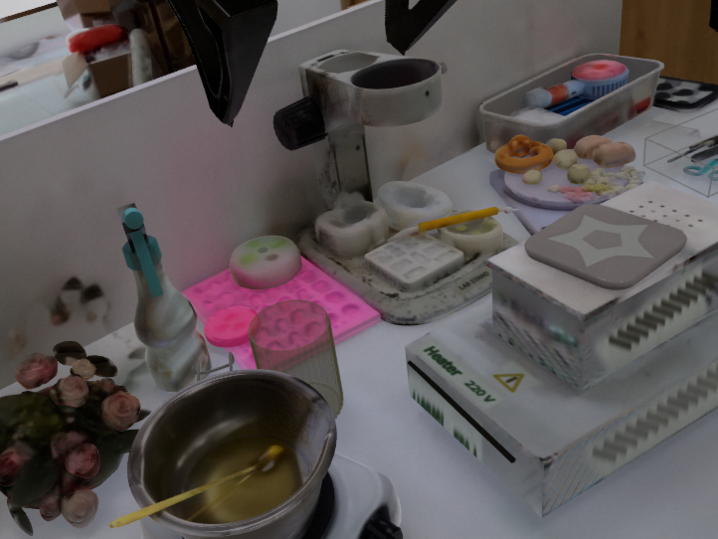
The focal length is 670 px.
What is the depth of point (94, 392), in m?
0.55
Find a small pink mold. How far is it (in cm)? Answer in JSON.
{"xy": [226, 334], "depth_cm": 63.3}
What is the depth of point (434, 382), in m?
0.47
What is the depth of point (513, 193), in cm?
75.4
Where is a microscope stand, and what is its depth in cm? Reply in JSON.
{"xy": [329, 116], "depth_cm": 65.8}
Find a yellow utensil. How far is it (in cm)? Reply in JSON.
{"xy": [273, 455], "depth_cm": 42.0}
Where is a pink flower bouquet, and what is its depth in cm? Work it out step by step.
Position in the image: (29, 443)
Edge pixels: (1, 491), (118, 385)
Size in pixels = sqrt((118 - 1)^2 + (491 - 385)^2) = 158 px
Physical size: about 12.0 cm
Depth = focal length * physical size / size in pixels = 670 * 12.0 / 158 = 50.9 cm
